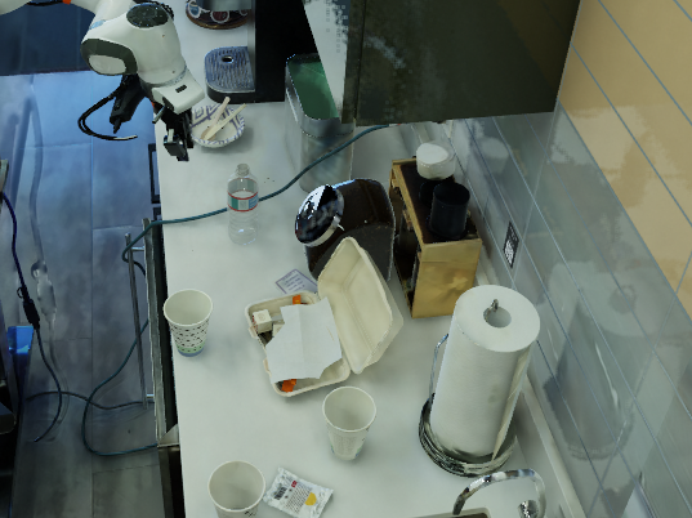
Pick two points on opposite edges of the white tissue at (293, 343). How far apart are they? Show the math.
Actual span ≈ 14.1 cm
Opposite edges: (265, 349), (337, 335)
Apparent span = sqrt((337 - 265)^2 + (349 - 335)^2) = 73 px
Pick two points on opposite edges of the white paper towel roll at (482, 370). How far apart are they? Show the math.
Actual span ≈ 13.3 cm
Opposite edges: (443, 358), (522, 383)
Apparent span = sqrt((522 - 443)^2 + (383 - 358)^2) = 83 px
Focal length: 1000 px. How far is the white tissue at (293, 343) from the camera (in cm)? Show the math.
Distance from the camera = focal length * actual span / apparent span = 1000 * 14.1 / 73 = 193.2 cm
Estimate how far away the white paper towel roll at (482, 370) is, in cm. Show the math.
Distance from the camera = focal length * actual span / apparent span = 1000 * 13.3 / 83 = 160.2 cm
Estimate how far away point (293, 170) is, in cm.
231.9
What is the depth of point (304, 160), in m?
2.21
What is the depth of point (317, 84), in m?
2.37
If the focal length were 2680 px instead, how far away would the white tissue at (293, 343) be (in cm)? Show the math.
Distance from the camera = focal length * actual span / apparent span = 2680 * 14.1 / 73 = 517.6 cm
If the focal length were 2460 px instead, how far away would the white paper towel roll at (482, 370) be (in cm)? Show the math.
Distance from the camera = focal length * actual span / apparent span = 2460 * 13.3 / 83 = 394.2 cm
